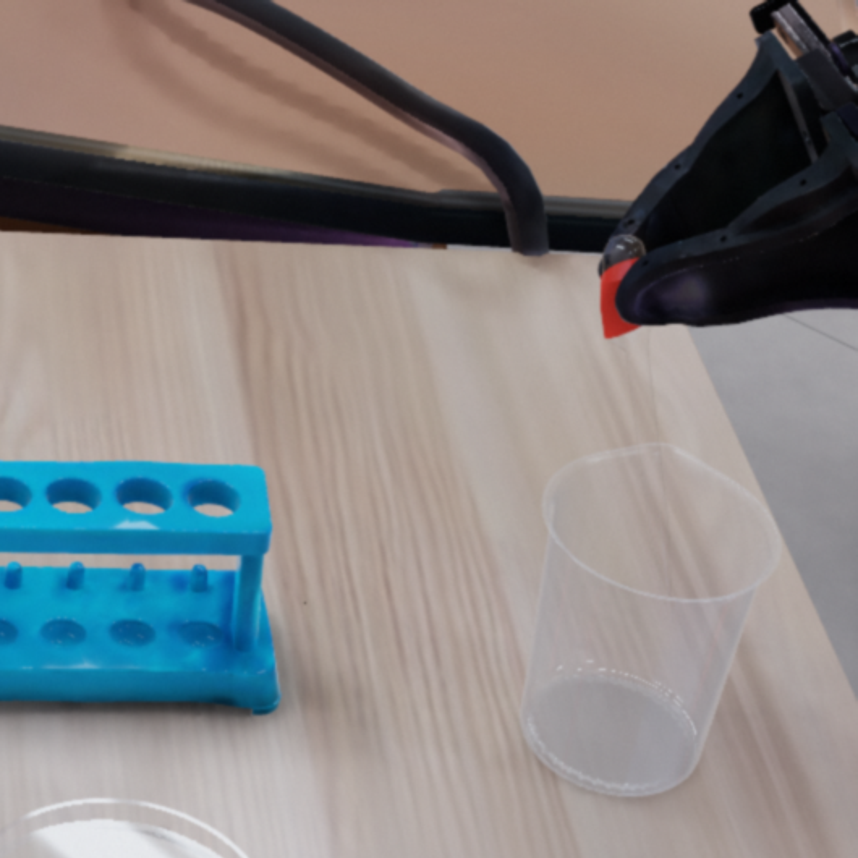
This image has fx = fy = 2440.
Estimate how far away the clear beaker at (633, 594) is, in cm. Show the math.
Real size ≈ 11.4 cm
Edge pixels: (560, 776), (691, 453)
Apparent size = √((691 − 560)² + (776 − 453)²) = 349 px
Distance from the camera = focal length × real size / apparent size = 2440 × 11.4 / 349 = 79.7 cm
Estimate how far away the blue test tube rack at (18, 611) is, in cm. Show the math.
Real size ≈ 7.9 cm
Edge pixels: (25, 700), (28, 461)
Apparent size = √((28 − 25)² + (700 − 461)²) = 239 px
Distance from the camera = focal length × real size / apparent size = 2440 × 7.9 / 239 = 80.7 cm
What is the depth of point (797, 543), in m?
2.184
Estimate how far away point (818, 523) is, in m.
2.211
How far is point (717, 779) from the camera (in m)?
0.816
